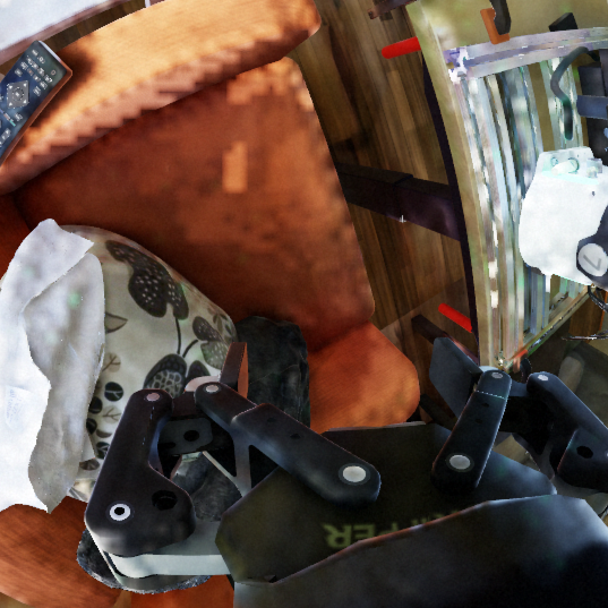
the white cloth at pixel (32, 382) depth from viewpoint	22.7 centimetres
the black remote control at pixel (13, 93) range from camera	22.4 centimetres
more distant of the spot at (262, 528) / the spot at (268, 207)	The spot at (268, 207)
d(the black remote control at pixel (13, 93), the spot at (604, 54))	79.2 centimetres
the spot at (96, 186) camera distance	47.5 centimetres
